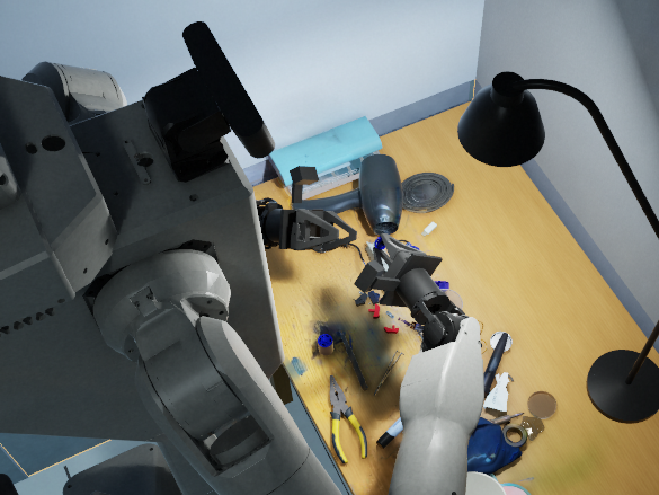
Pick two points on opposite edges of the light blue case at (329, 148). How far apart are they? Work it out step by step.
Physical size ≈ 21.3 cm
Endpoints: (276, 170), (374, 130)
Size in the image = √((374 - 276)² + (170 - 130)²) = 106 px
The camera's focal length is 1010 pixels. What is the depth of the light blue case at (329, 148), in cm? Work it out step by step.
Distance = focal length · physical size / size in the image = 1010 · 21.3 / 106 = 203.0 cm
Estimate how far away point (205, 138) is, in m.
1.104
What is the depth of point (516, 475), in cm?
171.7
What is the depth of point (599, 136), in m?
1.748
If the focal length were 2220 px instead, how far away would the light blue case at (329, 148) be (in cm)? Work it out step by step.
Distance = focal length · physical size / size in the image = 2220 · 21.3 / 106 = 446.1 cm
